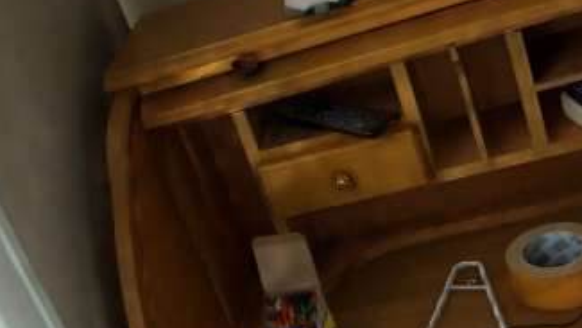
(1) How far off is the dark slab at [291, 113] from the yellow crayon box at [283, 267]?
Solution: 0.2 meters
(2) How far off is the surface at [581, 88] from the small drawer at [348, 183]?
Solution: 0.3 meters
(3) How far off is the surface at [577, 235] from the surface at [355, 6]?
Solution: 0.4 meters
